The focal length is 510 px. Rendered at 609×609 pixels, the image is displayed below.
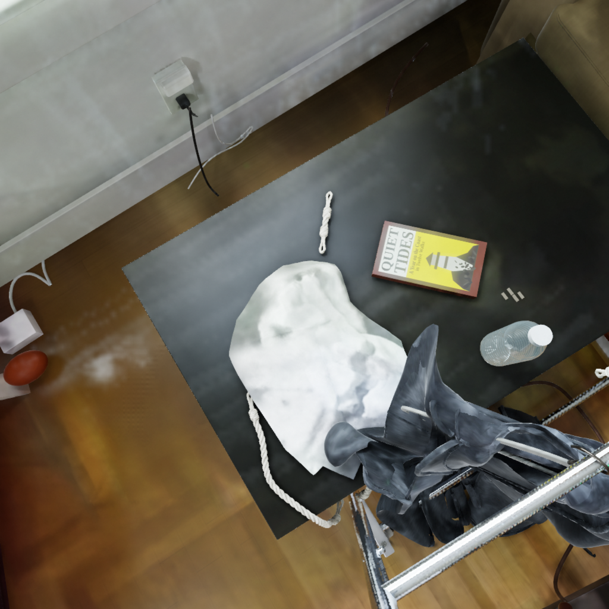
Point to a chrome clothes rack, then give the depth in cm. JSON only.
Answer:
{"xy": [436, 562], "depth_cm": 45.6}

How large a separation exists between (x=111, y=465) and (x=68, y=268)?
559mm

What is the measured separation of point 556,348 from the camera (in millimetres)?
902

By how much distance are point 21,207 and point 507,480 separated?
1.218m

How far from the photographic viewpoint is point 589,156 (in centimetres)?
96.8

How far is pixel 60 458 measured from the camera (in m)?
1.342

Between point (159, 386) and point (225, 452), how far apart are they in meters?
0.251

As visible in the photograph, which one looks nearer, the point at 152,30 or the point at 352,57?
the point at 152,30

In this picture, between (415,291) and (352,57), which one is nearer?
(415,291)

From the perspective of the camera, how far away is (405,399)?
710 millimetres

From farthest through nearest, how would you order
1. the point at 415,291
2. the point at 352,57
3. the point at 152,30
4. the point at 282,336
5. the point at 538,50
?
the point at 352,57
the point at 538,50
the point at 152,30
the point at 415,291
the point at 282,336

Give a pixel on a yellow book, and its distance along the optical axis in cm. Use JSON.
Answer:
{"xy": [427, 248], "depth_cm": 92.5}

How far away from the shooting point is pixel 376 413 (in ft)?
2.842

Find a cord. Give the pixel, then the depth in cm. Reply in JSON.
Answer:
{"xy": [264, 453], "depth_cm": 87.6}

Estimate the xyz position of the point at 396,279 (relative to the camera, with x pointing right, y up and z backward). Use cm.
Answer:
(16.6, 4.6, -91.6)

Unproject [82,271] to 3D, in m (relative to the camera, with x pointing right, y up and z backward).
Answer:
(-0.628, 0.093, -1.438)

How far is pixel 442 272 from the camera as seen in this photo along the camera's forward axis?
3.003ft

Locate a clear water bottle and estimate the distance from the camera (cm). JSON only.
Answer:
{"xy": [508, 347], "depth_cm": 76.2}

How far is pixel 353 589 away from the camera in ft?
4.118

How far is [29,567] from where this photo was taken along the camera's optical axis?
4.244ft

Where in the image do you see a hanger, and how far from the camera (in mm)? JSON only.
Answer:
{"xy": [563, 460], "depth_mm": 543}

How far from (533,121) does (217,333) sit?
729mm
